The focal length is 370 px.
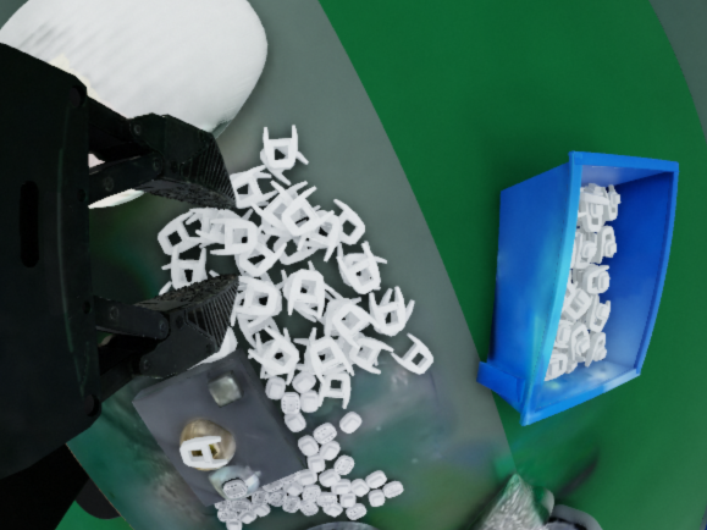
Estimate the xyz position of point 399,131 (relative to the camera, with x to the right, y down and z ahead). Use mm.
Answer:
(35, -99, 264)

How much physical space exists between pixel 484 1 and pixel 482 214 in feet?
0.668

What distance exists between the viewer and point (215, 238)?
0.736 feet

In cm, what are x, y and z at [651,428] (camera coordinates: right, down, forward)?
(41.0, 22.5, 36.4)

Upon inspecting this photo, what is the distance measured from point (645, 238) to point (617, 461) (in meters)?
0.307

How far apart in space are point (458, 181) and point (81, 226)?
25.9cm

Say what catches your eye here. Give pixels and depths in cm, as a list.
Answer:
- dark grey jig block (230, 408): 23.3 cm
- white plastic bracket (258, 308): 22.6 cm

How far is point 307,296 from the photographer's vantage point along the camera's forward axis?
9.18 inches

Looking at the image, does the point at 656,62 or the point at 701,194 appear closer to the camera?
the point at 656,62

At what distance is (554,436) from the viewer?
0.320 meters

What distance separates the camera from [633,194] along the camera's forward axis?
26.3cm

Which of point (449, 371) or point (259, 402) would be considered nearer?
point (259, 402)

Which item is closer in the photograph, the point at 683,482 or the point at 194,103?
the point at 194,103

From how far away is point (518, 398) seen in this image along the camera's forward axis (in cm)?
24.5

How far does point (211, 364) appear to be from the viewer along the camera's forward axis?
23.7 cm

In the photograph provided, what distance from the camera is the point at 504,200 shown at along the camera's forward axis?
0.911ft

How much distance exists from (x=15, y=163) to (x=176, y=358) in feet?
0.306

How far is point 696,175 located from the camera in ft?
1.146
